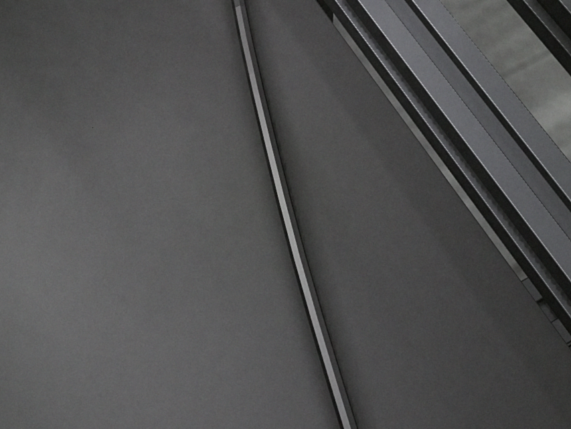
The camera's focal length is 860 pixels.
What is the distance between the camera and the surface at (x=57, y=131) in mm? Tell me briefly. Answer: Around 369 mm.
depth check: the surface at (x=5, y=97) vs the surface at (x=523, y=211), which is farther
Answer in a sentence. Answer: It would be the surface at (x=5, y=97).
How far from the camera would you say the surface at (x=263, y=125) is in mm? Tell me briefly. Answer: Looks like 360 mm.
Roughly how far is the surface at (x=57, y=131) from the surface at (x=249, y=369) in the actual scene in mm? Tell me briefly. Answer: Looks like 134 mm.
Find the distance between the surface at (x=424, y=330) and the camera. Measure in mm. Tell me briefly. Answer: Maybe 330 mm.
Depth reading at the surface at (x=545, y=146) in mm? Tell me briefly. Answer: Estimated at 333 mm.
